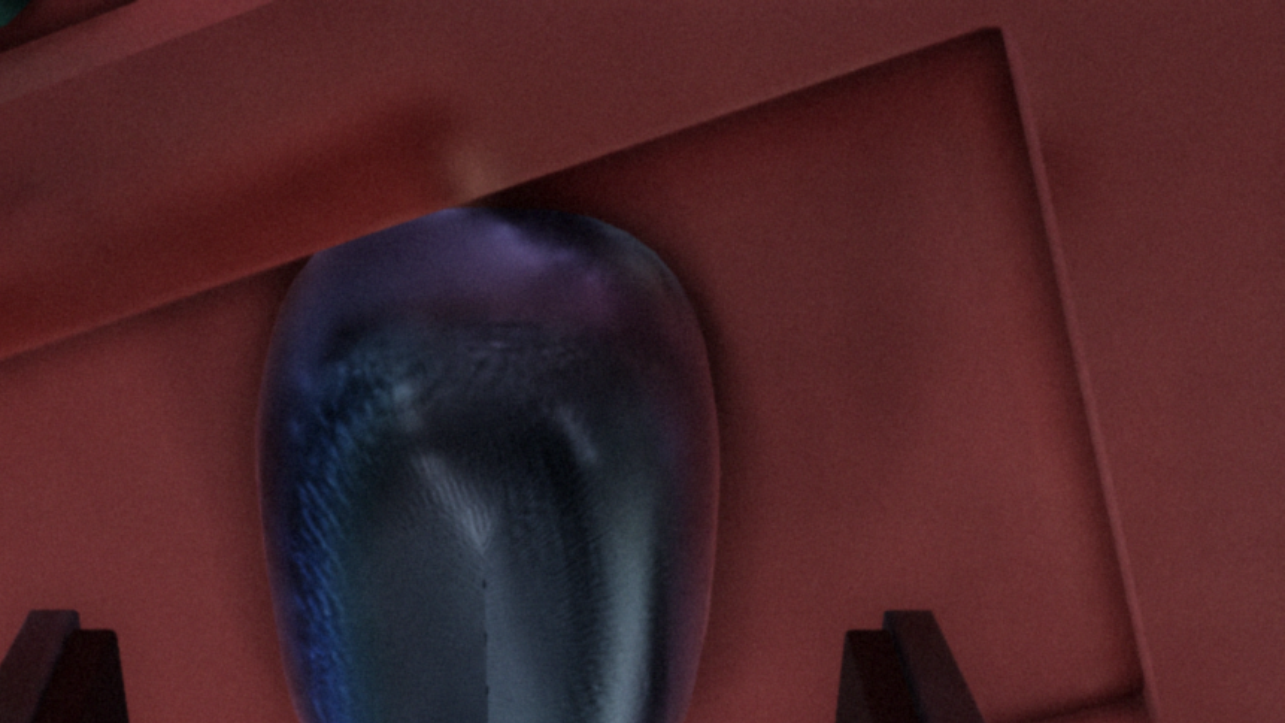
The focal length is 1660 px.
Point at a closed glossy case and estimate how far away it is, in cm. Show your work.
Location: (567, 460)
Opposite edges: (261, 524), (717, 524)
Size in the image = 717 - 261 = 456 px
Actual size ≈ 3.8 cm
Distance from the camera = focal length · actual size / size in the image = 1660 · 3.8 / 456 = 13.8 cm
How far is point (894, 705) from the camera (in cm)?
11.2
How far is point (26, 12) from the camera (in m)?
0.125
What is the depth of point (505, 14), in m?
0.114
